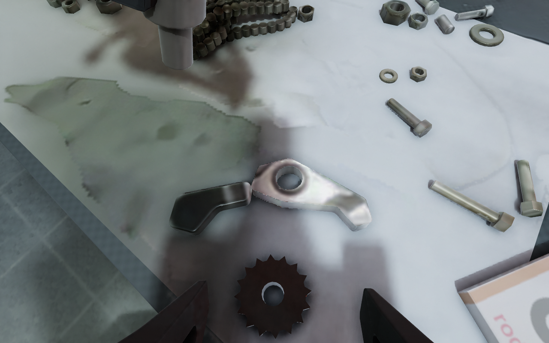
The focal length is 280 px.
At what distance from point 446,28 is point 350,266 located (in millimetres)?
187

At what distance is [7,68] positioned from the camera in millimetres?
200

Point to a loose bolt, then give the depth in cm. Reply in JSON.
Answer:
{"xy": [529, 206], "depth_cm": 13.5}

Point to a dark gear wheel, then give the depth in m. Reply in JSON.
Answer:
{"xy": [279, 273], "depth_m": 0.119}

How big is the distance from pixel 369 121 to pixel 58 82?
209 millimetres

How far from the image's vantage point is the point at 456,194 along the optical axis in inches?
5.53

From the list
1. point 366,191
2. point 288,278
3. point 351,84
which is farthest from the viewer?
point 351,84

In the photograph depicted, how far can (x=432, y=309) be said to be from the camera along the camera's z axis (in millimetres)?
121

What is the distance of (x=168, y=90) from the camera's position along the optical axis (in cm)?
18.6

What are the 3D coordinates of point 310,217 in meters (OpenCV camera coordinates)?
(0.018, 0.023, 0.142)

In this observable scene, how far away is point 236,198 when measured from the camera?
0.460ft

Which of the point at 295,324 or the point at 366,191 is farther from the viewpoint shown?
the point at 366,191

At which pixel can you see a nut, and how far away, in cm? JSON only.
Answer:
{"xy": [393, 16], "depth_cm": 20.7}

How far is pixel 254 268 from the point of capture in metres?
0.120

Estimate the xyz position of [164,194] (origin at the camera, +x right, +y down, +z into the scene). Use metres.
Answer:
(-0.059, 0.013, 0.150)

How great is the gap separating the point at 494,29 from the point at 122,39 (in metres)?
0.276

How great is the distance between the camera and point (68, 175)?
157mm

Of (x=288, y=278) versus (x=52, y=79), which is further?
(x=52, y=79)

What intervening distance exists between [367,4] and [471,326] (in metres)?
0.228

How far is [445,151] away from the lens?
15.9 centimetres
